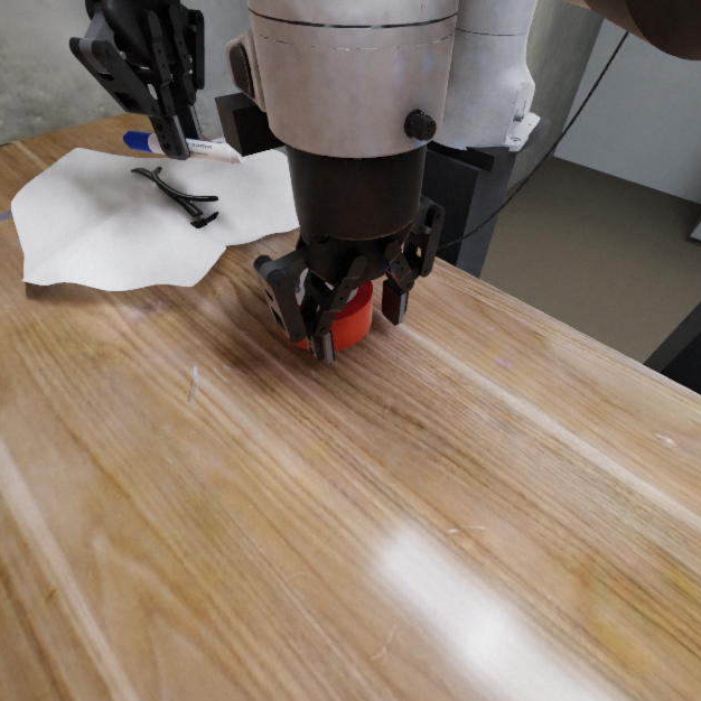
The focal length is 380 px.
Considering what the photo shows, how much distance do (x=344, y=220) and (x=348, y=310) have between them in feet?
0.400

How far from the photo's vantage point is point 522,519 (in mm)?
245

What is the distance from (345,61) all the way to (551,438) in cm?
27.1

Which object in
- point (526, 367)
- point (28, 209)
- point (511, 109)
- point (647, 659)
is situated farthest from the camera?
point (511, 109)

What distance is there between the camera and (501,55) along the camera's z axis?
473mm

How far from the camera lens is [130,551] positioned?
24.3 centimetres

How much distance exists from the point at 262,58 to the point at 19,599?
30.5 centimetres

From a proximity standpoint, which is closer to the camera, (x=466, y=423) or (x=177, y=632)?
(x=177, y=632)

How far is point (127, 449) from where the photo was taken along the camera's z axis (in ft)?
0.930

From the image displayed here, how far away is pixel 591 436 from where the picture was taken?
0.914 ft

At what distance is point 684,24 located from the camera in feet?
0.283

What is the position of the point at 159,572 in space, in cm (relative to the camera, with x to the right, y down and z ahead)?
(-10.9, 12.7, 23.5)

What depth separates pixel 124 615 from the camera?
22.3cm

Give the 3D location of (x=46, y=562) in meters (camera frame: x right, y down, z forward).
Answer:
(-0.175, 0.122, 0.241)

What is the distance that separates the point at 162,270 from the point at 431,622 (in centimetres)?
35.1

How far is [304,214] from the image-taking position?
20.8 centimetres

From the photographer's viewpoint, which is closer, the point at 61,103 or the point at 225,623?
the point at 225,623
